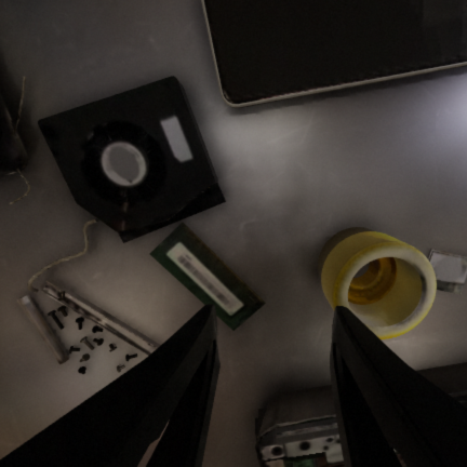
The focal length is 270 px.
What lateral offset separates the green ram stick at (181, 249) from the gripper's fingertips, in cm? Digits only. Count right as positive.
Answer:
-5.2
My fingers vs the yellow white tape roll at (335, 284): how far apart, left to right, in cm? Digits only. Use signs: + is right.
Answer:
+2.8
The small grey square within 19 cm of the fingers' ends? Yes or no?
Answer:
yes
